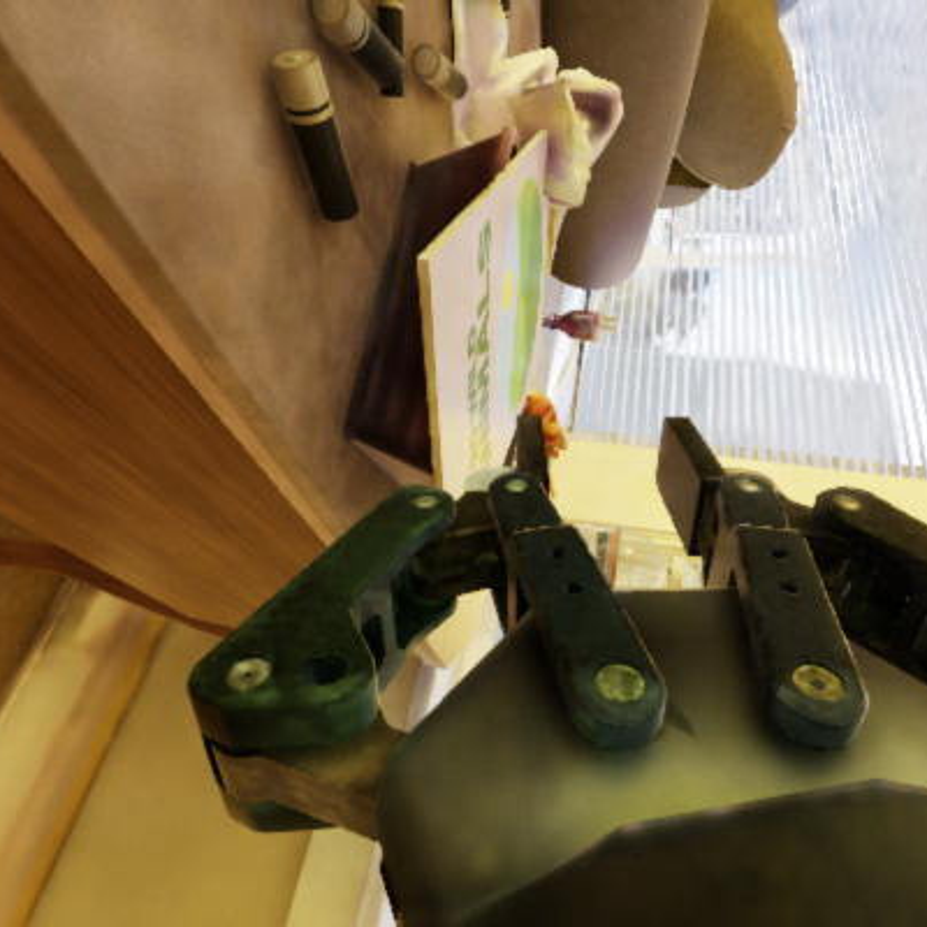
### How do I reposition the tool tip sideways and up or down so it's aimed at the magazine seen at (485, 323) in centimeters? A rough figure will do.
3 cm to the left; 1 cm up

### Moving forward 4 cm along where it's aimed, does the hand stay short of the magazine seen at (485, 323)? Write 1 for yes and 0 for no.
1

### Figure out whether pixel (184, 237) lies left or right of the hand.
left

### Tell me which way, left or right, the TCP should go for pixel (258, 427).
left

